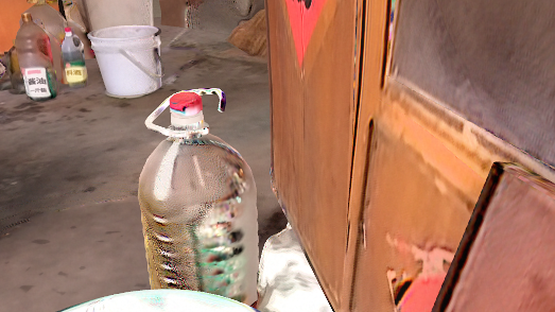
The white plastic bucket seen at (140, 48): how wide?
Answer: Around 0.7 feet.
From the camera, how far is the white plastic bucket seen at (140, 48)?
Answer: Around 5.9 feet.
